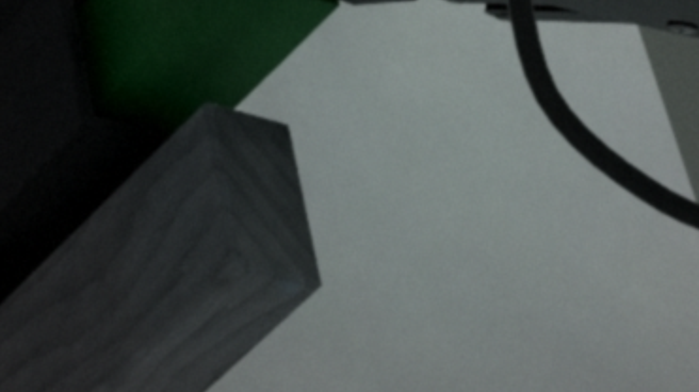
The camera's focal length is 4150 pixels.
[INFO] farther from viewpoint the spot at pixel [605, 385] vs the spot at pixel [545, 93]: The spot at pixel [605, 385].
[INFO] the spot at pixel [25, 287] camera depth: 0.639 m.
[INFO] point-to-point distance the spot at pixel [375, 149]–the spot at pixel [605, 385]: 0.063 m.
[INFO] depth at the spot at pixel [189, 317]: 0.602 m.
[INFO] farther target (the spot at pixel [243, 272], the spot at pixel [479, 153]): The spot at pixel [479, 153].
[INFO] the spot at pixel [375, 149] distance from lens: 0.796 m.
